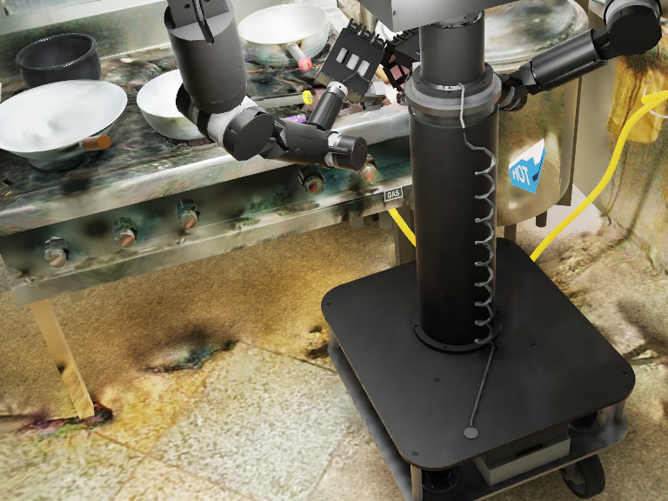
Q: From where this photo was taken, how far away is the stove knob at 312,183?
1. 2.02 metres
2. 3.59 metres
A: 1. 2.02 metres
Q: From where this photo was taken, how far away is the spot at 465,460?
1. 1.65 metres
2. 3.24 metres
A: 1. 1.65 metres
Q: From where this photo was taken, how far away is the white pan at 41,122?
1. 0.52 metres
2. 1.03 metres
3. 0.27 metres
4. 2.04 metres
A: 4. 2.04 metres
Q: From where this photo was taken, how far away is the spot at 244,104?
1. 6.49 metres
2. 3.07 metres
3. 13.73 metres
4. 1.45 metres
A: 4. 1.45 metres
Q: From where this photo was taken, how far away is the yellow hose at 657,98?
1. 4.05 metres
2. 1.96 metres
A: 2. 1.96 metres
